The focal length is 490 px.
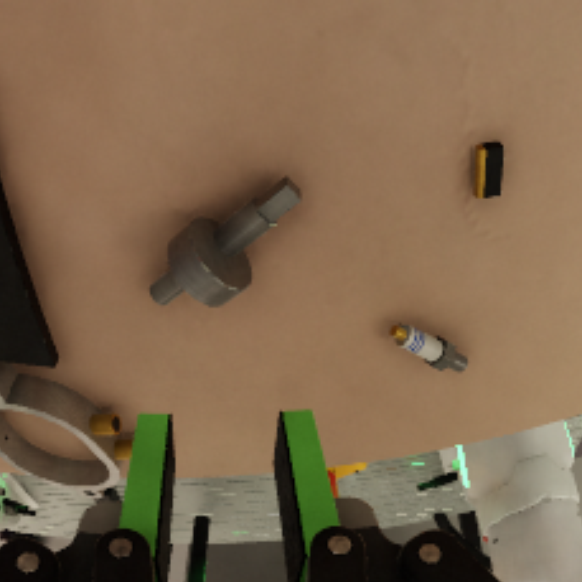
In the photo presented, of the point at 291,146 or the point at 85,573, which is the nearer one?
the point at 85,573

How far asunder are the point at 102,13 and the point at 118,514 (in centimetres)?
15.9

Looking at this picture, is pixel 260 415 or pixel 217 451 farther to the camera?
pixel 217 451

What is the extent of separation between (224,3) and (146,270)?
0.423ft

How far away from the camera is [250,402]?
0.302 m

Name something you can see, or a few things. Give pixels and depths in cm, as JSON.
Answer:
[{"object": "housing", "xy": [24, 456], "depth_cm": 33.4}, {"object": "shaft", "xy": [214, 250], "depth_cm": 19.2}, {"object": "plug", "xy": [430, 349], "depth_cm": 25.3}]

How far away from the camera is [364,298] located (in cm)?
24.4

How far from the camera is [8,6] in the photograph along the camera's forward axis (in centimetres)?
13.5

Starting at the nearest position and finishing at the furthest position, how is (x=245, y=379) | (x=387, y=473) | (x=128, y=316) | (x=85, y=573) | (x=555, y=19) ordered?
(x=85, y=573) → (x=555, y=19) → (x=128, y=316) → (x=245, y=379) → (x=387, y=473)

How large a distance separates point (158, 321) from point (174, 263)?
73 millimetres

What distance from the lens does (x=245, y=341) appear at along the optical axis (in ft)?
0.859

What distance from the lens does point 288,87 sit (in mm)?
169

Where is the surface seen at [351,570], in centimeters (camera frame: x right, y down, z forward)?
(1.4, 5.6, 8.7)

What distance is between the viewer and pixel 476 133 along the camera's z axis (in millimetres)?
185

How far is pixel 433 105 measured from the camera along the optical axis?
17.6 cm

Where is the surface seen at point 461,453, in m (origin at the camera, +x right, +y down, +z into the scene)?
(0.208, 0.196, 0.543)

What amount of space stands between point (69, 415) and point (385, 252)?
0.213 m

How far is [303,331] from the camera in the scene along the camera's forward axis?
10.16 inches
